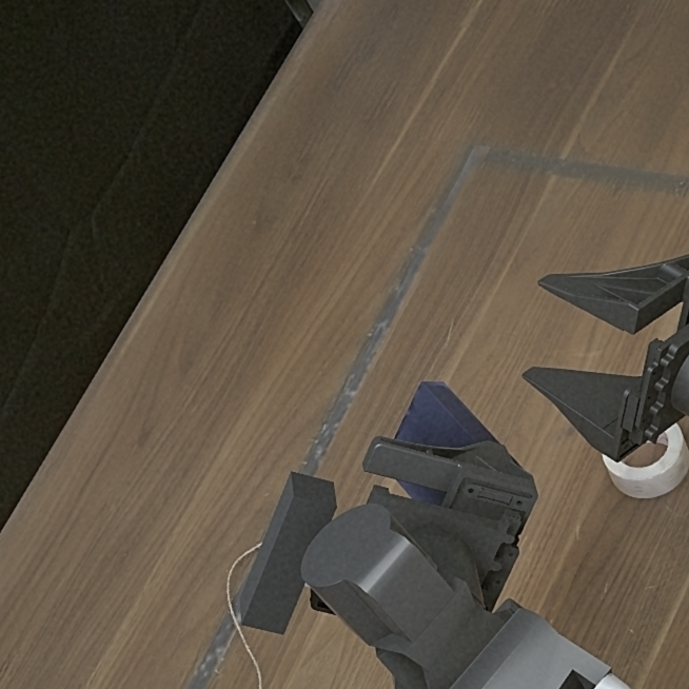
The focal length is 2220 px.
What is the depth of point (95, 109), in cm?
202.6
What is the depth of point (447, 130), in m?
2.097
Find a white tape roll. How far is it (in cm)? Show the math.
Pixel: (674, 461)
Edge pixels: (613, 481), (688, 451)
Span in pixels = sqrt((688 - 613)^2 + (481 - 451)^2) = 81 px
Real span ≈ 6.5 cm
Distance = focal length * real span / span in pixels = 2220 * 6.5 / 81 = 178.1 cm
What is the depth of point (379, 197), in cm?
207.4
